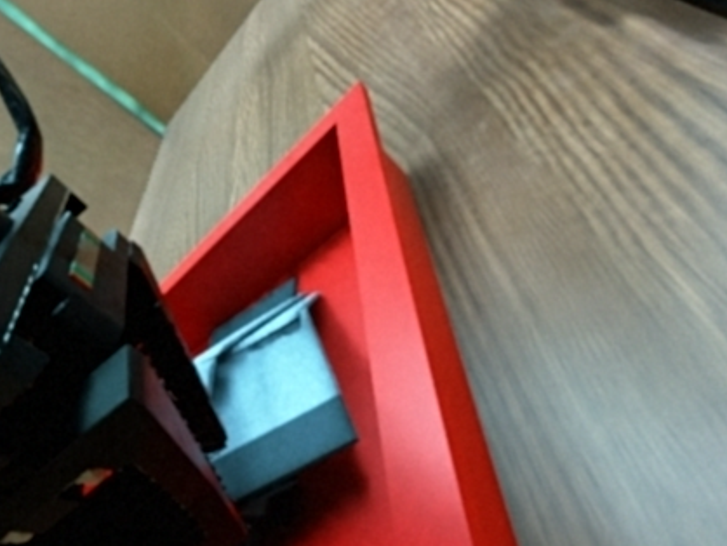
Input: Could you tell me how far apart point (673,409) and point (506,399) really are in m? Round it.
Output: 0.06 m
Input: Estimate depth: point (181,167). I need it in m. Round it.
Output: 0.94 m
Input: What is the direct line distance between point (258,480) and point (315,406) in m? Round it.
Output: 0.04 m
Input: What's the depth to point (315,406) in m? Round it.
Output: 0.20 m
